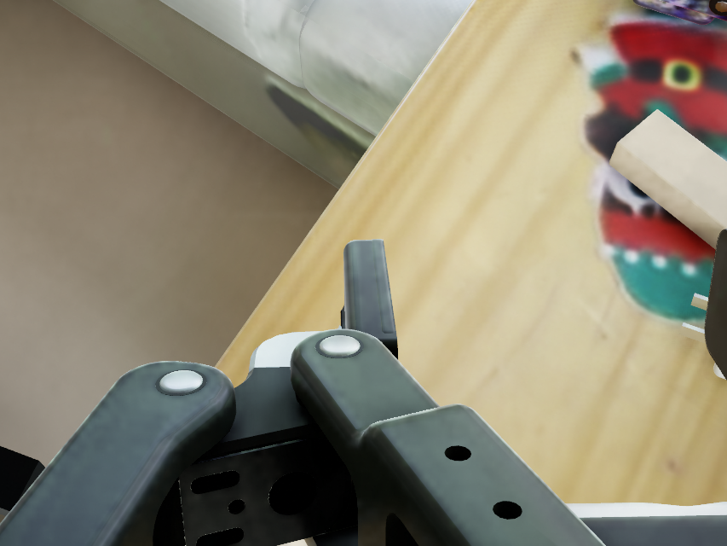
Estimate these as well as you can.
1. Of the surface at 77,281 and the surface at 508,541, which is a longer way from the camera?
The surface at 77,281.
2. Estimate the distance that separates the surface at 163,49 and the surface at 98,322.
About 0.43 m.
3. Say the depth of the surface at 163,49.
About 1.53 m.
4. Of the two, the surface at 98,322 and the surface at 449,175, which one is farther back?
The surface at 98,322.
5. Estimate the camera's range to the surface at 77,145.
About 1.59 m.
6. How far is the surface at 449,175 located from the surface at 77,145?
About 1.31 m.
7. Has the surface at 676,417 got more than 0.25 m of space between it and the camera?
Yes.
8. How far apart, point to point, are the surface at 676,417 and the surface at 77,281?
About 1.24 m.
